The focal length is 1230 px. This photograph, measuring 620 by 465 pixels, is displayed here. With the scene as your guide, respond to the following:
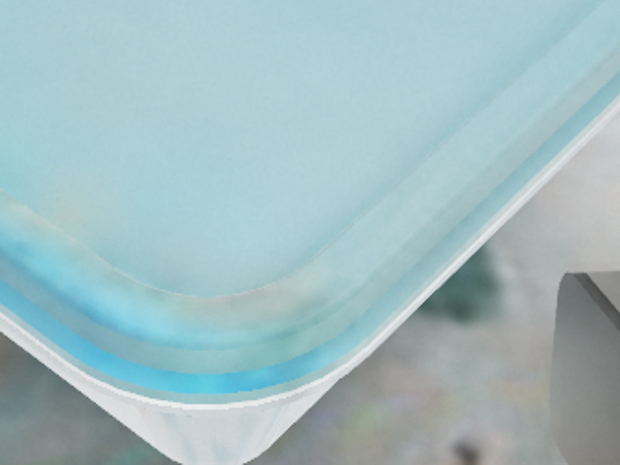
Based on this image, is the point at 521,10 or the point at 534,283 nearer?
the point at 521,10

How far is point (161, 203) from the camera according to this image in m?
0.14

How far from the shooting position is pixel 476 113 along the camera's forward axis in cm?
14.2

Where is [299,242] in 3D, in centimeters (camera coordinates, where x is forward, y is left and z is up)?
(13.3, 0.1, -0.1)

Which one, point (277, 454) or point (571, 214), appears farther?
point (571, 214)

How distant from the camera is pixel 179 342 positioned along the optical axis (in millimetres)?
120

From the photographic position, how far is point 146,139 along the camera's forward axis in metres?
0.14

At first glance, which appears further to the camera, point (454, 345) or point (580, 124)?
point (454, 345)

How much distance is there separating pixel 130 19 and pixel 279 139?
2.7 cm

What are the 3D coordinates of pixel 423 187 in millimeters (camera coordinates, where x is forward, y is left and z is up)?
(134, -12, 5)

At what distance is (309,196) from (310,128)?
1.0 cm

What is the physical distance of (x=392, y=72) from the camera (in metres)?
0.15

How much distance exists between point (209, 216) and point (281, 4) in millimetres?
36

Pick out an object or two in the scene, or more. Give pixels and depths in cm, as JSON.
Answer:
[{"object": "plastic container", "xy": [181, 441], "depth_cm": 15.1}]

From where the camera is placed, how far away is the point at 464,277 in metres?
0.19

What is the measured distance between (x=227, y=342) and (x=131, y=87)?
0.133ft

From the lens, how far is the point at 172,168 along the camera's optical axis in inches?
5.47

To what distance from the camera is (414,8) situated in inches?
6.21
